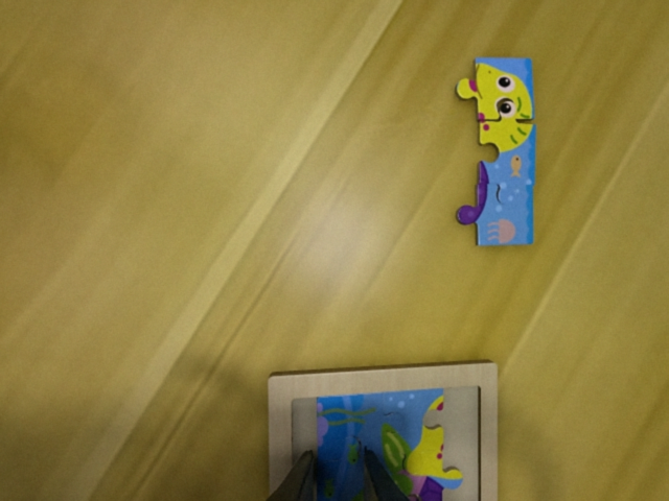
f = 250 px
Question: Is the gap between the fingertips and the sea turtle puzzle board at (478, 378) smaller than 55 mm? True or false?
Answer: false

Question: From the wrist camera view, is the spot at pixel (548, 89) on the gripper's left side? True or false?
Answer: false

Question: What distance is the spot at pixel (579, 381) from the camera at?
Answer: about 132 mm

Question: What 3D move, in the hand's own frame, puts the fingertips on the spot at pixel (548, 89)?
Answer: 106 mm right / 178 mm up / 13 mm forward

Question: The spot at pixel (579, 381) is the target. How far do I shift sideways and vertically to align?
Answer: 126 mm right / 28 mm up

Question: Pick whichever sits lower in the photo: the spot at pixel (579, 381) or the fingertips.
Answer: the fingertips

